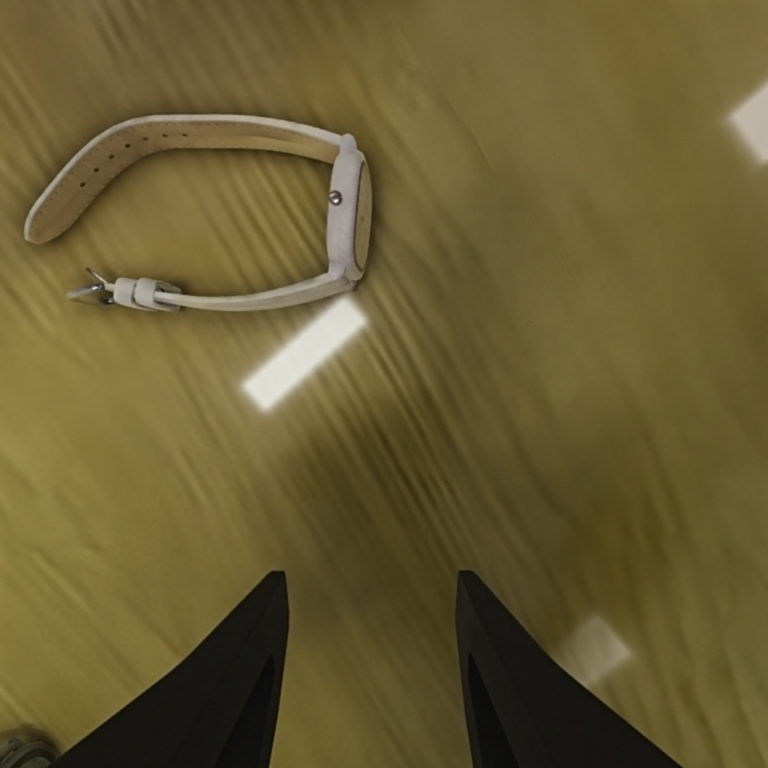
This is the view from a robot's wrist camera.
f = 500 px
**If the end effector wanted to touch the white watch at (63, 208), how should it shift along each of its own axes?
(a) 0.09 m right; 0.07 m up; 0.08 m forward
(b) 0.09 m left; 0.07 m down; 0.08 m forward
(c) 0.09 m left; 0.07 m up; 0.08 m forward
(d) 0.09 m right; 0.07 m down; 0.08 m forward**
c

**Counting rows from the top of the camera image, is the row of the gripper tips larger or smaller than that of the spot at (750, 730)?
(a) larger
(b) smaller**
b

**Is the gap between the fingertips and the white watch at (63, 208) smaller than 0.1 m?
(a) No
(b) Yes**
a

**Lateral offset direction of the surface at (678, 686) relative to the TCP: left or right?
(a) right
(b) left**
a

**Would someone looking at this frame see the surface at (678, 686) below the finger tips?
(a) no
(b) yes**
b

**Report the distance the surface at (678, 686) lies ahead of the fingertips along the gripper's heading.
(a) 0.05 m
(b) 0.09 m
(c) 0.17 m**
a

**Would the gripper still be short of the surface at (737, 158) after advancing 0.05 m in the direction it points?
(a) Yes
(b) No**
a

